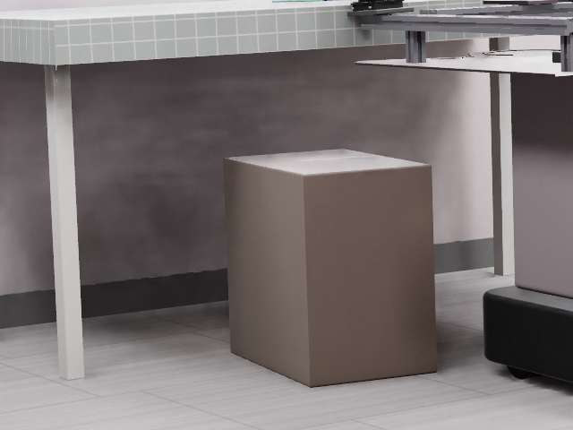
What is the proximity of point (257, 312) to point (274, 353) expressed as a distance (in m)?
0.114

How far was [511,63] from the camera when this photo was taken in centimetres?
429.1

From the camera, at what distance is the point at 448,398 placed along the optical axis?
162.90 inches

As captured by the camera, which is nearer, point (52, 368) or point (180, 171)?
point (52, 368)

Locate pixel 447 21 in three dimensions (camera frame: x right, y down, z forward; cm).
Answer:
(32.0, -38.6, 425.1)

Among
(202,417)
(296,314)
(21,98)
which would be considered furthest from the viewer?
(21,98)

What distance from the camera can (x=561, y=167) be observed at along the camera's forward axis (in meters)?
4.177

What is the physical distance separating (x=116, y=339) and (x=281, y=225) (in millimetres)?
719

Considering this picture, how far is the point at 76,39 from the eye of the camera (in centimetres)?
425.3

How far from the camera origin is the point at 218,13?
4.403 m

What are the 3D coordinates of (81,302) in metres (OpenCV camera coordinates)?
(-0.496, 0.212, 5.179)

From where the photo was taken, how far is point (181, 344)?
4799 millimetres

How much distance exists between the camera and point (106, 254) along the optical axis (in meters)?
5.212

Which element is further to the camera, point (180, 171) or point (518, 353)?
point (180, 171)

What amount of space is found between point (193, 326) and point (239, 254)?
495 mm

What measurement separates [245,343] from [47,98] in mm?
682

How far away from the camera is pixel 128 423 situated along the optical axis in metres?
4.016
